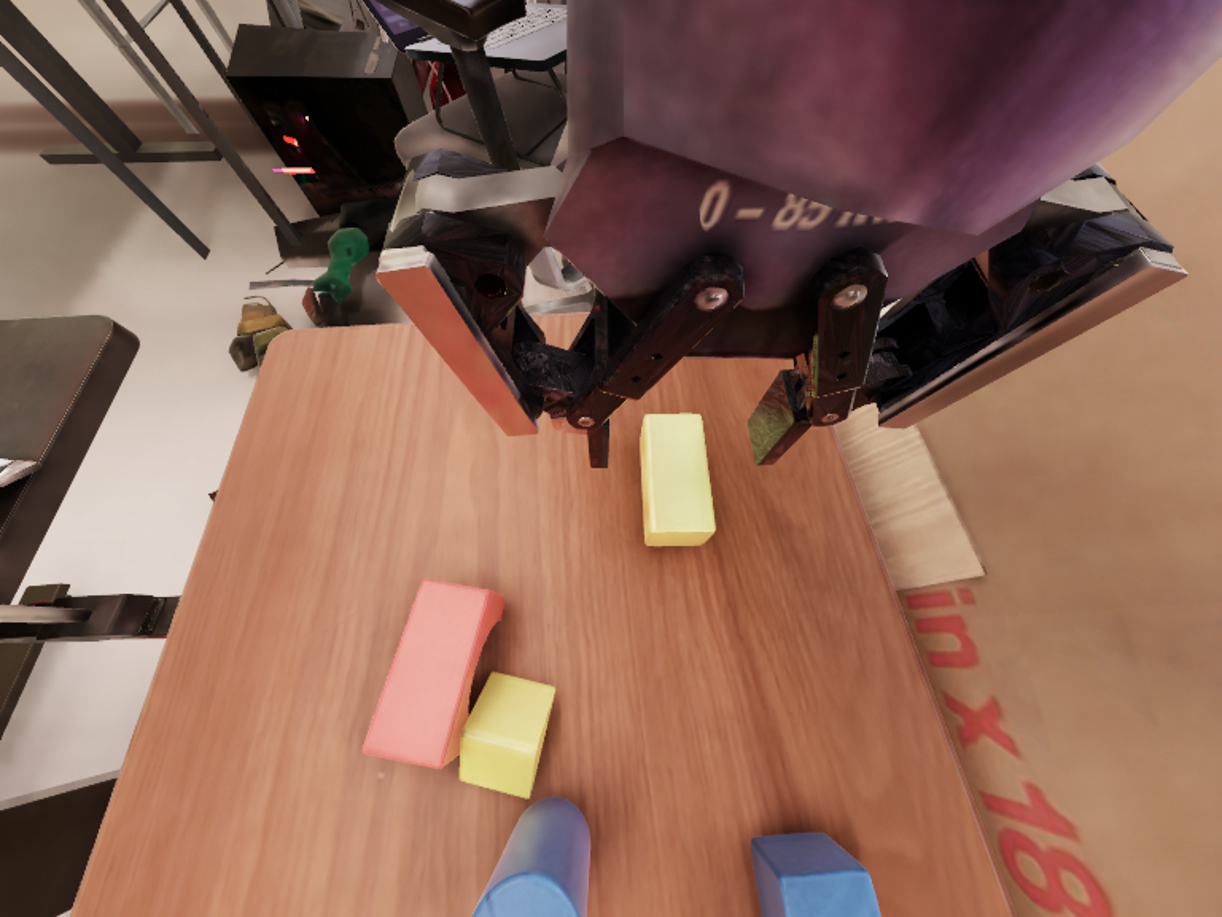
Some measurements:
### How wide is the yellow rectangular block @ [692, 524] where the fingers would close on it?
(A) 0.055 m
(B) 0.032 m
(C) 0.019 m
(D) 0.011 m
B

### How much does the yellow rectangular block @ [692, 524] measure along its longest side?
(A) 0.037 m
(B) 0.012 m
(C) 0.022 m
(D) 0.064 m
D

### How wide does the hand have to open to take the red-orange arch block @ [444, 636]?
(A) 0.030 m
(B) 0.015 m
A

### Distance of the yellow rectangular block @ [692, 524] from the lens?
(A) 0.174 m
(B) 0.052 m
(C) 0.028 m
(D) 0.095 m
A

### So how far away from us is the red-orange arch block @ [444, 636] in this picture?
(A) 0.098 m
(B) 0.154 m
B

